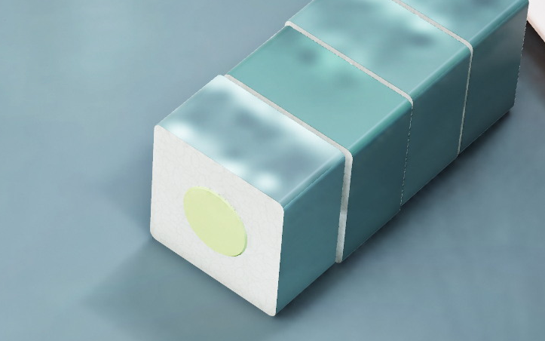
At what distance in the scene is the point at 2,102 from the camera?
0.81 metres

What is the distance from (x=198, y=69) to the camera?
823mm

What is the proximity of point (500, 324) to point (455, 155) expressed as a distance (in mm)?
49

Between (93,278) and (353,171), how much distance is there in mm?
64

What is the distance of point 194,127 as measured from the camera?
2.490ft

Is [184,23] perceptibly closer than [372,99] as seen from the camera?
No

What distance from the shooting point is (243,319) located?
0.77 metres

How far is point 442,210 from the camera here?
797 mm

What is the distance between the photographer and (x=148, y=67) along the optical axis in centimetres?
82.3

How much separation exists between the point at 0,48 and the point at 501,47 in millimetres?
120

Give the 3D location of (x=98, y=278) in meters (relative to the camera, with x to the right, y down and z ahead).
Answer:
(-0.039, 0.024, 0.777)

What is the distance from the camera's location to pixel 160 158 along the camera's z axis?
2.513 feet

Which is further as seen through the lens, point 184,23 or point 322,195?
point 184,23

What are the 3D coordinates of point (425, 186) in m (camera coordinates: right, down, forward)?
(0.035, 0.004, 0.801)

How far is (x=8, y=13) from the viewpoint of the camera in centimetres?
83.3

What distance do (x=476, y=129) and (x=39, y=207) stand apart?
10.3 cm

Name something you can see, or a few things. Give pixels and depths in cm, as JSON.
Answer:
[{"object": "dark green block", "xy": [249, 207], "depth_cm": 75.4}]
